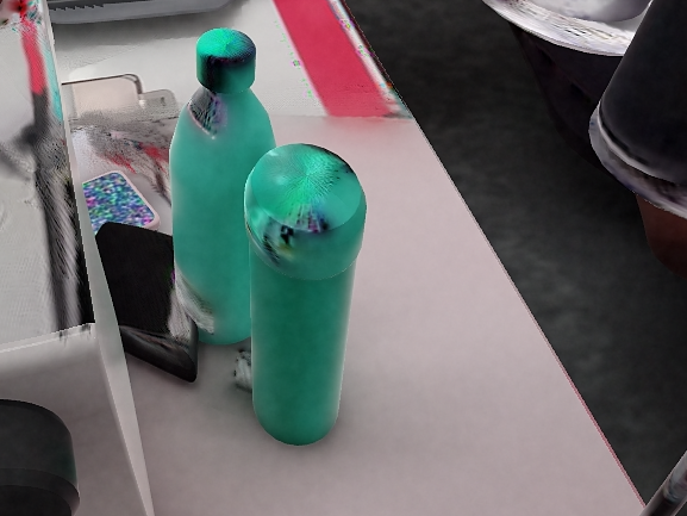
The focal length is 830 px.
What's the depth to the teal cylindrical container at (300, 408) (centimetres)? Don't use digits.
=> Fifty-two centimetres.
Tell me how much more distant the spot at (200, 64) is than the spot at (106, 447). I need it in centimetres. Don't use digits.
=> Seven centimetres.
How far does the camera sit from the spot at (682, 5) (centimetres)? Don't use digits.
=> Twenty-five centimetres.
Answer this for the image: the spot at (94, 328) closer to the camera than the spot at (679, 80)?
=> No.
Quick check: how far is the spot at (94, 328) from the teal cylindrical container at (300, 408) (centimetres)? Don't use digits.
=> Twenty-one centimetres.
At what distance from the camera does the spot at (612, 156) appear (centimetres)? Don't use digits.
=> Twenty-nine centimetres.
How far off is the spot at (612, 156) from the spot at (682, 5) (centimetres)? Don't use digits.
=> Six centimetres.
